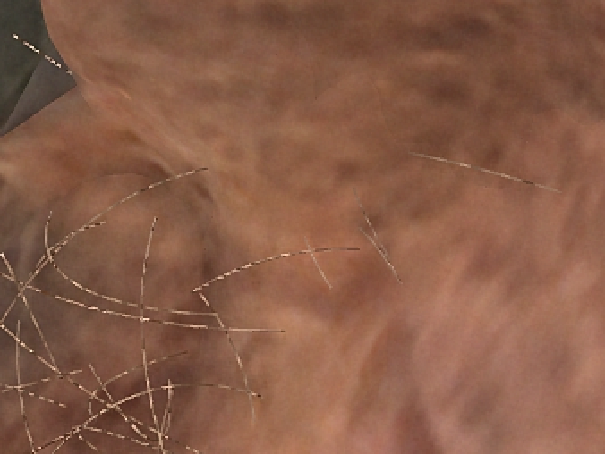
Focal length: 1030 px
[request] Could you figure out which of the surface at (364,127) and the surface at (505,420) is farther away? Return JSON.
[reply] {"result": "surface at (364,127)"}
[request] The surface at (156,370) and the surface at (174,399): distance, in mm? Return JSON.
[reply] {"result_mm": 15}
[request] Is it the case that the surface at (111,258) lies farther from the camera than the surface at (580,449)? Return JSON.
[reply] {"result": true}
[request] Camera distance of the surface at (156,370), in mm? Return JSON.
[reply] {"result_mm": 422}
